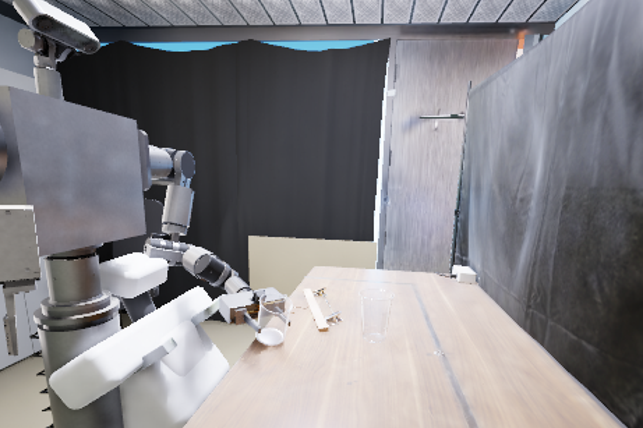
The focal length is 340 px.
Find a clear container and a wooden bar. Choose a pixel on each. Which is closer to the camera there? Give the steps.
Clear container: pixel (375, 315), depth ≈ 85.3 cm
Wooden bar: pixel (313, 303), depth ≈ 111.5 cm
Compare the depths: 85.3 < 111.5
Answer: clear container
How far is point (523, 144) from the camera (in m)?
1.115
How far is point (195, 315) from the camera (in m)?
1.086
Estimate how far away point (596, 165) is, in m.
0.731
